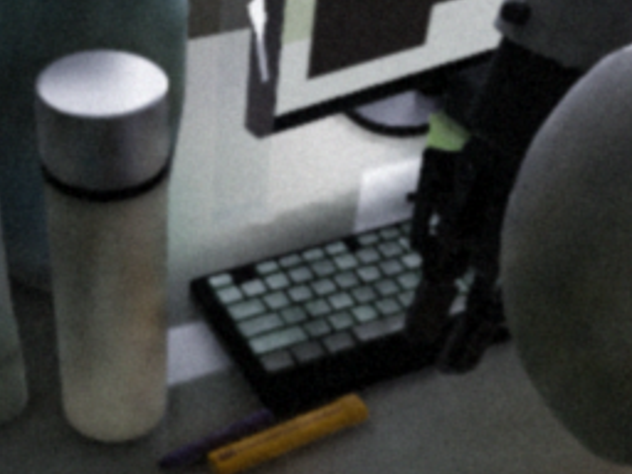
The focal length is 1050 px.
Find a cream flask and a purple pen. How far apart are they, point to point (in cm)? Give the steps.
Cream flask: at (109, 309), depth ≈ 56.1 cm
Purple pen: at (257, 418), depth ≈ 64.2 cm
Gap in the image plane ≈ 10.4 cm
Depth gap = 64.2 - 56.1 = 8.1 cm
Distance = √(gap in the image plane² + depth gap²) = √(10.4² + 8.1²) = 13.2 cm
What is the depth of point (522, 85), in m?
0.502
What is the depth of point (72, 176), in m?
0.503
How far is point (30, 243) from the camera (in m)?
0.687
